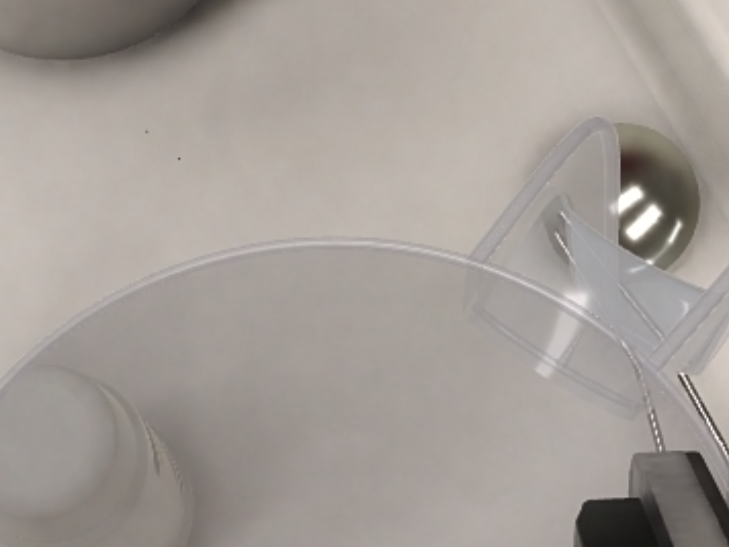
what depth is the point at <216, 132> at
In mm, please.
393
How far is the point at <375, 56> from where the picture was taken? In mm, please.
400
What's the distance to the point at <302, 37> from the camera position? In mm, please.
401
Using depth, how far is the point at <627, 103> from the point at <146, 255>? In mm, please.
121
